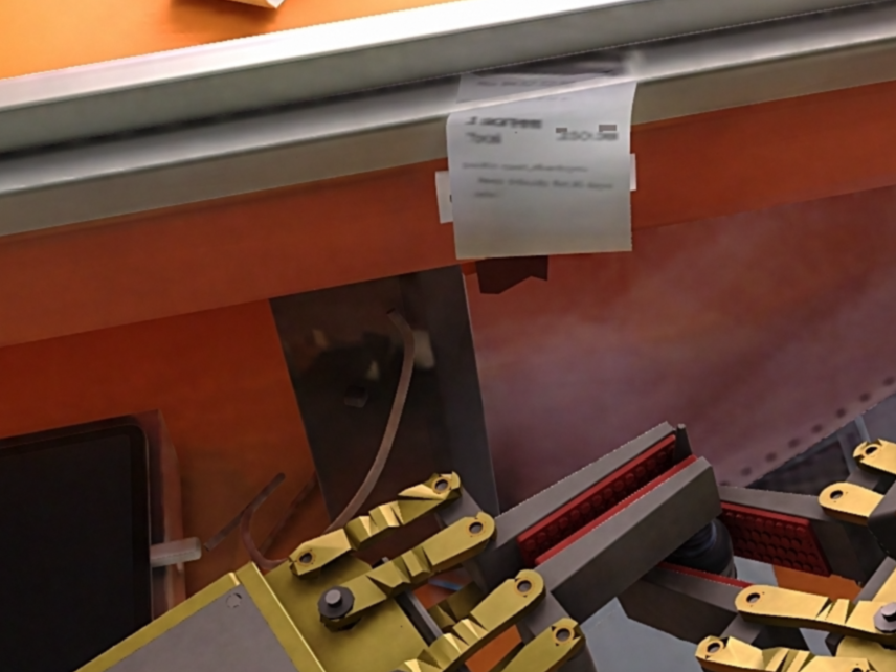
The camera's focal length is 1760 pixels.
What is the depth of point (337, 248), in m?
0.581
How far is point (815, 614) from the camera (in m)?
0.473
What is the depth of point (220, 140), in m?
0.546
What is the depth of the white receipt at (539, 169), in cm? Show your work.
True size ~ 6.4 cm
Opposite edges: (435, 175), (635, 165)
Apparent size = sqrt((635 - 435)**2 + (175 - 165)**2) = 200 px
Depth = focal length * true size / apparent size = 1760 * 6.4 / 200 = 56.3 cm
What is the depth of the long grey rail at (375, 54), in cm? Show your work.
True size ~ 2.2 cm
Opposite edges: (369, 16), (381, 87)
Apparent size = sqrt((381 - 369)**2 + (87 - 16)**2) = 72 px
Depth = focal length * true size / apparent size = 1760 * 2.2 / 72 = 53.8 cm
